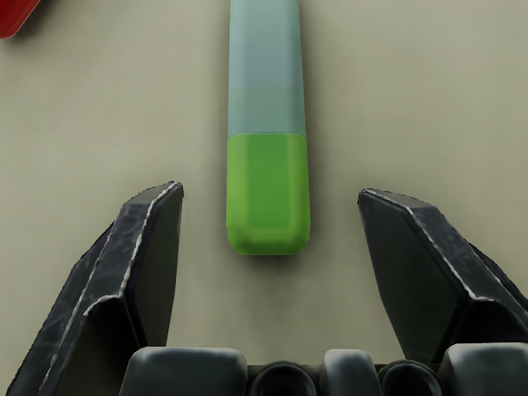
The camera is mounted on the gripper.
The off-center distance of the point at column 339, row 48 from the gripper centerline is 2.9 centimetres to the right.
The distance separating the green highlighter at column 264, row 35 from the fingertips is 5.9 centimetres.
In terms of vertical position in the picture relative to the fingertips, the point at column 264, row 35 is further up.
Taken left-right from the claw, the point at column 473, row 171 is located 7.4 centimetres to the right.
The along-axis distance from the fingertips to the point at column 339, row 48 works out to 5.8 centimetres.
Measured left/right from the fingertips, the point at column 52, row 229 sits 7.4 centimetres to the left.
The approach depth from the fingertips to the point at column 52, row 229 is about 0.8 centimetres.
